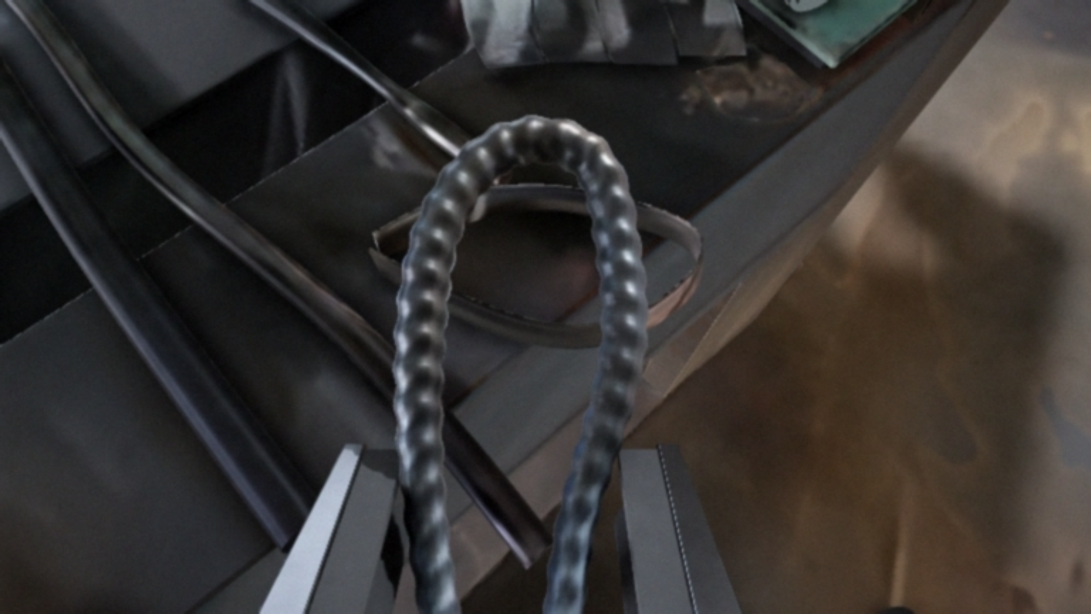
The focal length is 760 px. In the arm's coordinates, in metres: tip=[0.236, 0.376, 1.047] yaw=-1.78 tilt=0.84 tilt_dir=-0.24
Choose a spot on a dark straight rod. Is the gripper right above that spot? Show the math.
Dark straight rod: at (120, 282)
Going straight down, the gripper lands at: (513, 605)
Gap right in the picture ≈ -0.176 m
Gap up in the picture ≈ 0.112 m
Picture right, in the arm's axes = (cos(yaw), sin(yaw)) = (cos(-1.78), sin(-1.78)) = (-0.208, -0.978)
Picture up, in the arm's axes = (-sin(yaw), cos(yaw)) = (0.978, -0.208)
Move = gap right · picture right + gap up · picture up = -0.176 · (-0.208, -0.978) + 0.112 · (0.978, -0.208) = (0.146, 0.149) m
Target = tip + move = (0.236, 0.376) + (0.146, 0.149) = (0.382, 0.525) m
Length of the move = √(0.146² + 0.149²) = 0.209 m
Lined up (within 0.02 m)? 0.209 ≥ 0.02, so no
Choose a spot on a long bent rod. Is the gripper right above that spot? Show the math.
Long bent rod: at (233, 239)
Going straight down, the gripper lands at: (513, 605)
Gap right in the picture ≈ -0.133 m
Gap up in the picture ≈ 0.138 m
Picture right, in the arm's axes = (cos(yaw), sin(yaw)) = (cos(-1.78), sin(-1.78)) = (-0.208, -0.978)
Picture up, in the arm's axes = (-sin(yaw), cos(yaw)) = (0.978, -0.208)
Move = gap right · picture right + gap up · picture up = -0.133 · (-0.208, -0.978) + 0.138 · (0.978, -0.208) = (0.163, 0.101) m
Target = tip + move = (0.236, 0.376) + (0.163, 0.101) = (0.399, 0.477) m
Length of the move = √(0.163² + 0.101²) = 0.192 m
Lined up (within 0.02 m)? 0.192 ≥ 0.02, so no
